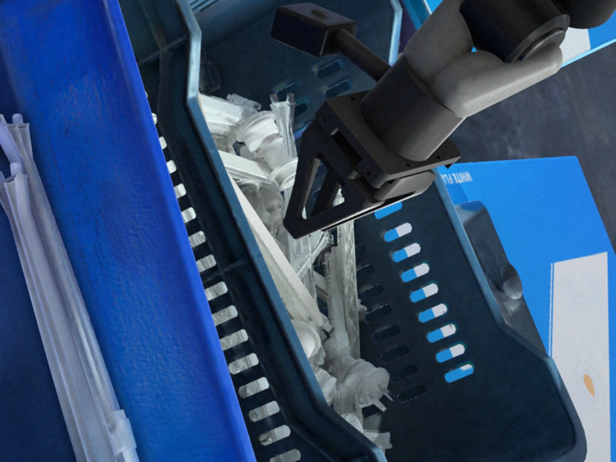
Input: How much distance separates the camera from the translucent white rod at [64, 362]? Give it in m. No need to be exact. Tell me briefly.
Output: About 1.2m.
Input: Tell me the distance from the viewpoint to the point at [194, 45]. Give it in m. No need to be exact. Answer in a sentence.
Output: The point at [194, 45] sits about 1.4m away.
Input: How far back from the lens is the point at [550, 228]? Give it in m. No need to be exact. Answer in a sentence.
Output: It's roughly 2.0m from the lens.
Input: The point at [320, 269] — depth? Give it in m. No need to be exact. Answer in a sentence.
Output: The camera is 1.8m from the point at [320, 269].
